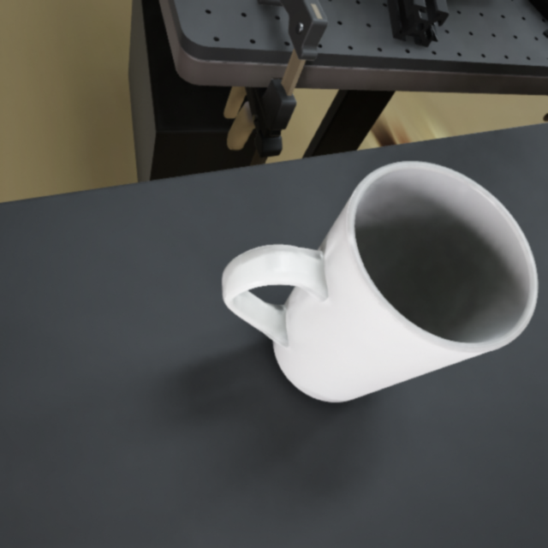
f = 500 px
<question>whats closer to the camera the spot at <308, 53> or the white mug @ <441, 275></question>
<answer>Should be the white mug @ <441, 275>.</answer>
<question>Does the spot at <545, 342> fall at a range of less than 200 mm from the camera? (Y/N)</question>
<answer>N</answer>
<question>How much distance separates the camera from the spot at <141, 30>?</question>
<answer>Around 930 mm.</answer>
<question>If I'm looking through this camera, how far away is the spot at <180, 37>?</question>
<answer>The depth is 397 mm.</answer>
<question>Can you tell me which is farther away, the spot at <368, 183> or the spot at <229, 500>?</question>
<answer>The spot at <229, 500> is deeper.</answer>
